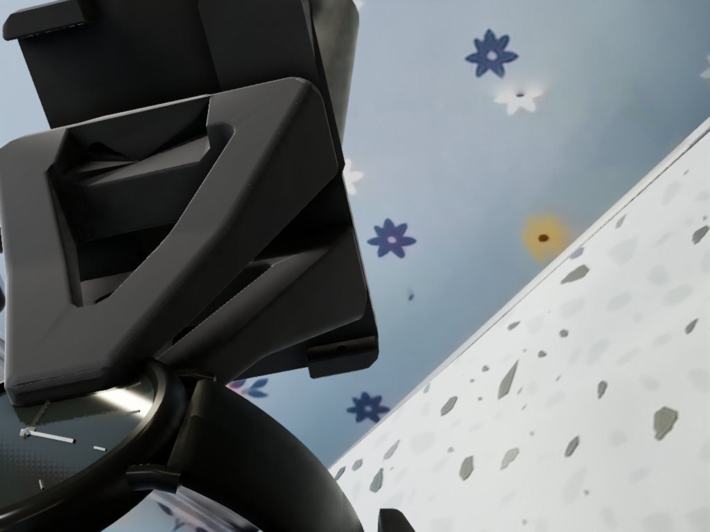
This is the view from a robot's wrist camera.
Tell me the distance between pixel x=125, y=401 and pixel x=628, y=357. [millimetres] 373 mm
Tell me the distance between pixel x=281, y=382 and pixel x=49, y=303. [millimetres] 609 mm
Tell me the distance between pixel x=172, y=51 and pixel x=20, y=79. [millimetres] 490 mm
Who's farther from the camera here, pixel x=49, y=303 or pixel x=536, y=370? Pixel x=536, y=370
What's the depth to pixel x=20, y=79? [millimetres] 589 mm
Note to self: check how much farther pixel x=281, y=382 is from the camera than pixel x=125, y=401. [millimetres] 617 mm
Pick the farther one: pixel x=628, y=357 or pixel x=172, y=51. Pixel x=628, y=357
